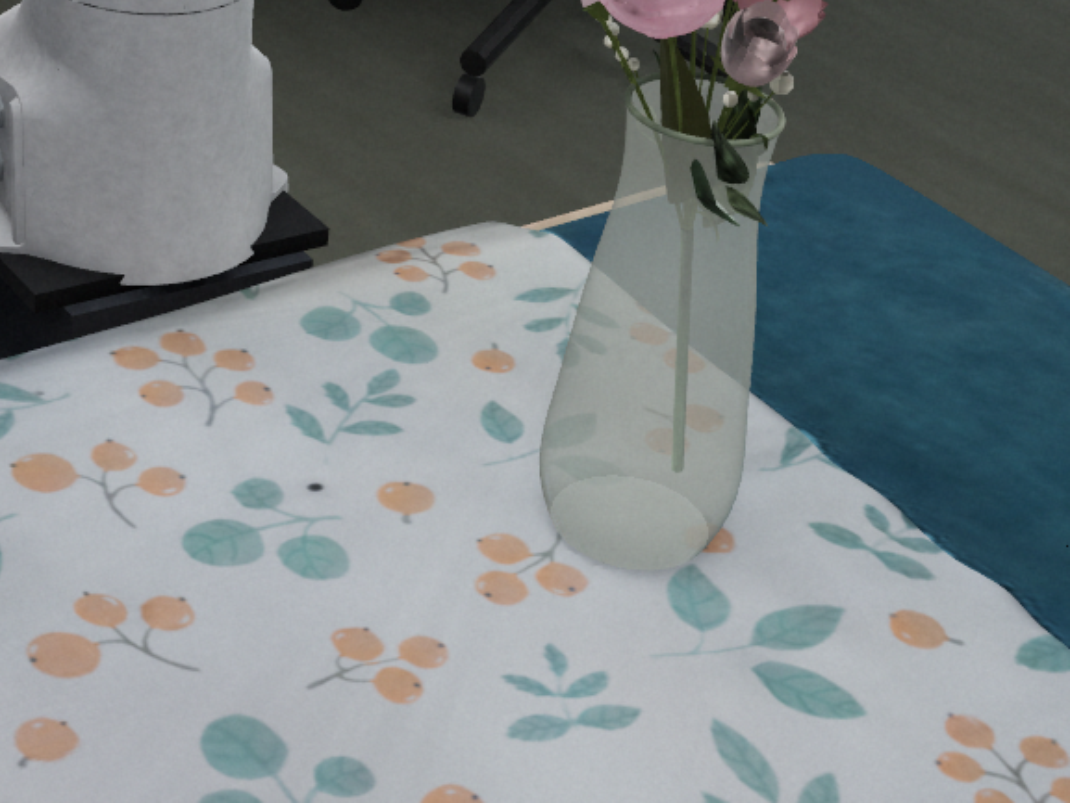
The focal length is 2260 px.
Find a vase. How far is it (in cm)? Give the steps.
Location: (651, 414)
Opposite edges: (578, 306), (752, 346)
Span in the image = √((752 − 578)² + (346 − 306)²) = 179 px
Real span ≈ 7.4 cm
Depth = focal length × real span ÷ span in the image = 2260 × 7.4 ÷ 179 = 93.4 cm
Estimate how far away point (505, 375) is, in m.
1.105
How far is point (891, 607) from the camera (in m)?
0.982
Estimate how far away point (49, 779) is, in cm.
82.8
